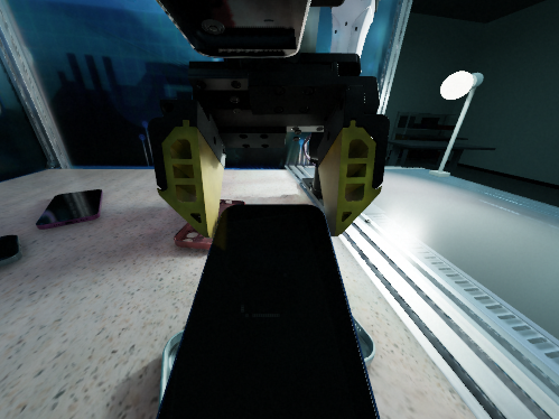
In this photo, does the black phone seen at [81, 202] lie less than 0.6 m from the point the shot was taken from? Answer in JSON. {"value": true}
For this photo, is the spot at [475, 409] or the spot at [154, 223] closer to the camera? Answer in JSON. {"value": "spot at [475, 409]"}
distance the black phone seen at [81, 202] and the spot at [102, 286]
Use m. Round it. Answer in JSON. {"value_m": 0.25}
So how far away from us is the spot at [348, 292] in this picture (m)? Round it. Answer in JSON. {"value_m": 0.21}
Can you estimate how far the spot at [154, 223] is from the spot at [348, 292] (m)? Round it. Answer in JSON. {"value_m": 0.31}
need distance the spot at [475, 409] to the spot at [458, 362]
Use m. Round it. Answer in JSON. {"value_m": 0.03}
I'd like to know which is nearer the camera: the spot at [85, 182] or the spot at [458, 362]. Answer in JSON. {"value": "spot at [458, 362]"}
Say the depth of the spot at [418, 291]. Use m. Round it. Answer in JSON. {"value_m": 0.22}
